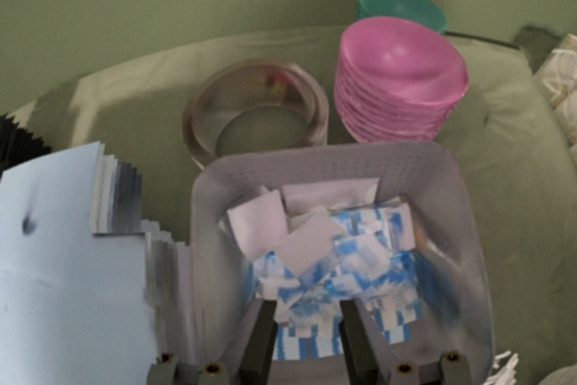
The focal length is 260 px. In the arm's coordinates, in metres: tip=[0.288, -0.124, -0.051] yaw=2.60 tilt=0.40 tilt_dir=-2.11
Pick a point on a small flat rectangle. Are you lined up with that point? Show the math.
Small flat rectangle: at (399, 231)
Going straight down, the gripper lands at: (308, 313)
Offset right in the picture: about 0.058 m
Offset up in the picture: about 0.049 m
Picture right, in the arm's axes = (cos(yaw), sin(yaw)) = (cos(2.60), sin(2.60)) = (-0.857, 0.516)
Picture up, in the arm's axes = (-sin(yaw), cos(yaw)) = (-0.516, -0.857)
Move = offset right * picture right + offset up * picture up = 0.058 * (-0.857, 0.516) + 0.049 * (-0.516, -0.857) = (-0.075, -0.012) m
New position = tip + move = (0.288, -0.124) + (-0.075, -0.012) = (0.213, -0.136) m
Distance to move = sqrt((-0.075)^2 + (-0.012)^2) = 0.076 m
Lined up (within 0.02 m)? 0.076 >= 0.02, so no
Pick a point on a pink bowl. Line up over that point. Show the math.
Pink bowl: at (420, 56)
Going straight down, the gripper lands at: (308, 313)
Offset right in the picture: about 0.081 m
Offset up in the picture: about 0.163 m
Picture right, in the arm's axes = (cos(yaw), sin(yaw)) = (cos(2.60), sin(2.60)) = (-0.857, 0.516)
Picture up, in the arm's axes = (-sin(yaw), cos(yaw)) = (-0.516, -0.857)
Move = offset right * picture right + offset up * picture up = 0.081 * (-0.857, 0.516) + 0.163 * (-0.516, -0.857) = (-0.154, -0.098) m
New position = tip + move = (0.288, -0.124) + (-0.154, -0.098) = (0.134, -0.222) m
Distance to move = sqrt((-0.154)^2 + (-0.098)^2) = 0.183 m
Lined up to begin with (within 0.02 m)? 0.183 >= 0.02, so no
